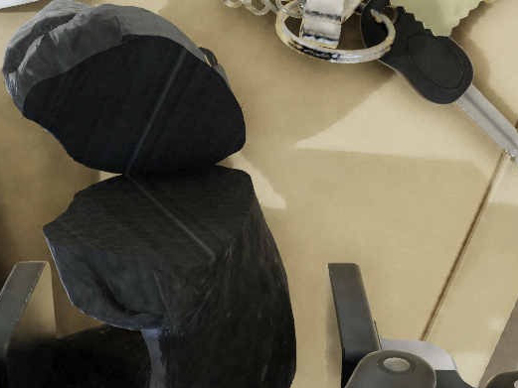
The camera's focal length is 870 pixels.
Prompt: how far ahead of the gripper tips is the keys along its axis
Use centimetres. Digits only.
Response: 4.4

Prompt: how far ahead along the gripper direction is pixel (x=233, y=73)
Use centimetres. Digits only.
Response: 4.8

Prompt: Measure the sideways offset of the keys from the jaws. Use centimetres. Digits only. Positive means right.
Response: 5.1

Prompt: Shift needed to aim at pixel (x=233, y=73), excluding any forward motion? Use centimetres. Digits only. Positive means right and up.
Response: 0.9, 3.6

